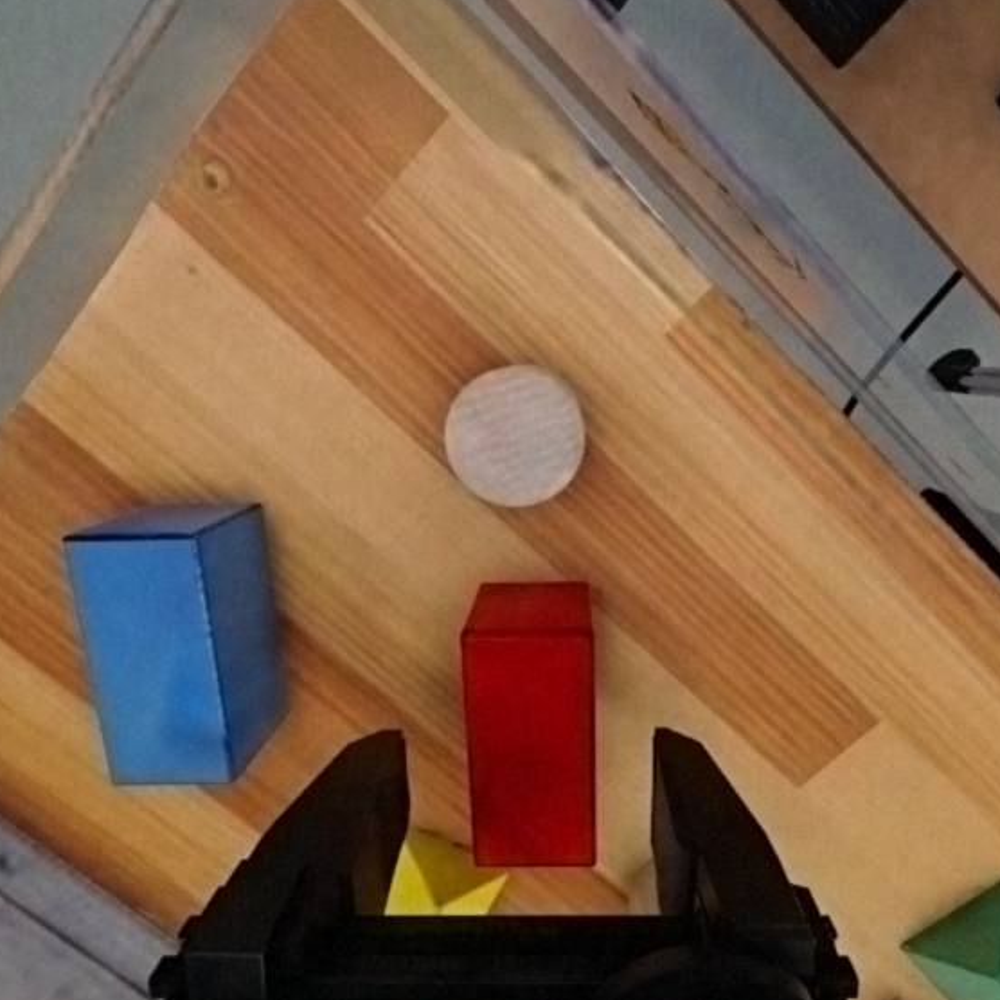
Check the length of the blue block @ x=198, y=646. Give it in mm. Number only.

66

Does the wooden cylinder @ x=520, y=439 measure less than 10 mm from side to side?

No

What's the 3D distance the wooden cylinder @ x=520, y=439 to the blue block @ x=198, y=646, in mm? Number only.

84

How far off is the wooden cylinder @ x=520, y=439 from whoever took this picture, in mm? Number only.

118

